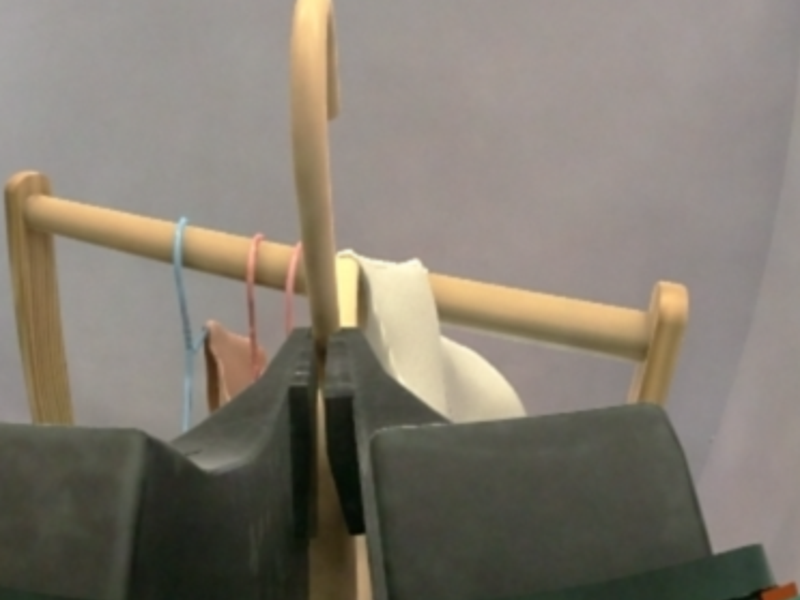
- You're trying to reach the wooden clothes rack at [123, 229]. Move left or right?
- left
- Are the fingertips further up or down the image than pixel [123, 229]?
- down
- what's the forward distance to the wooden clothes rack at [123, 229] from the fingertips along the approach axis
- 0.227 metres
